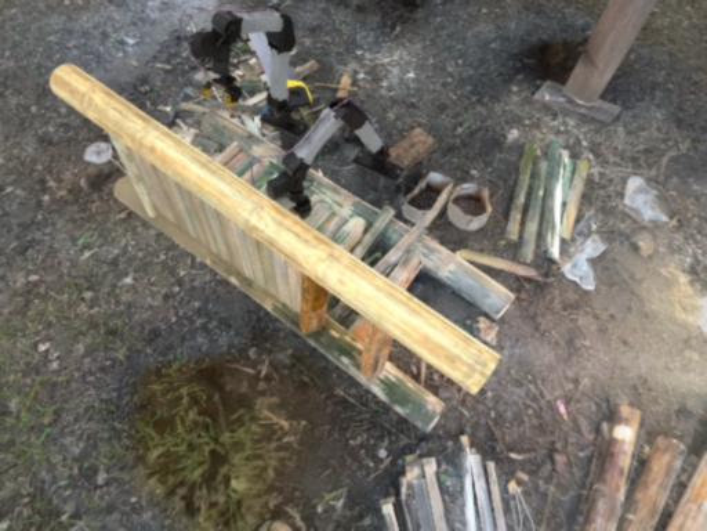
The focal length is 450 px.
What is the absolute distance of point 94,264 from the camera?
1.734m

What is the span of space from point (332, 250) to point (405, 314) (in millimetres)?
233

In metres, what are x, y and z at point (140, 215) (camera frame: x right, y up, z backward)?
(-0.841, 0.199, -1.782)

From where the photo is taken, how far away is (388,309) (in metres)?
1.031

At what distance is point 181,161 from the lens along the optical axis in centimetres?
119.9

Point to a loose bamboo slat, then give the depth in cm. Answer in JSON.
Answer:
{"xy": [530, 147], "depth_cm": 198.9}

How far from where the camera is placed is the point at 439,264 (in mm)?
1663

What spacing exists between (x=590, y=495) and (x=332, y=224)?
4.052 feet

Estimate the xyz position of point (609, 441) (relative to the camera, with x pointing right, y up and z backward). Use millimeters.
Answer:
(818, -562, -1444)

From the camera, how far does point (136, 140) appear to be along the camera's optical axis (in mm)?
1243

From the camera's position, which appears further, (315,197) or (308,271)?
(315,197)

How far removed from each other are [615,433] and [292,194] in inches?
51.77

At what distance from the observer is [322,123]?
4.667 feet

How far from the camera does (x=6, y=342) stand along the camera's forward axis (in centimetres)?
159.6

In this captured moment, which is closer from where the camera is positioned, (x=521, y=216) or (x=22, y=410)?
(x=22, y=410)

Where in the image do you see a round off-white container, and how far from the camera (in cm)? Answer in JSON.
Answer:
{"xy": [475, 221], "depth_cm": 178.4}

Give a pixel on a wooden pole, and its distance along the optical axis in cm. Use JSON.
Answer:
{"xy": [606, 508], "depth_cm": 131.0}

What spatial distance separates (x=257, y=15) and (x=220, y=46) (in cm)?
16.6

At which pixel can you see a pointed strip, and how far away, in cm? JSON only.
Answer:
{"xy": [464, 253], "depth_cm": 180.6}

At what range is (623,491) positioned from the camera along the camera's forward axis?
4.398 feet

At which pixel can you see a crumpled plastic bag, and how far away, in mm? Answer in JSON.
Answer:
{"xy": [575, 268], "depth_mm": 1750}

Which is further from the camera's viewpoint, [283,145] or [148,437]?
[283,145]
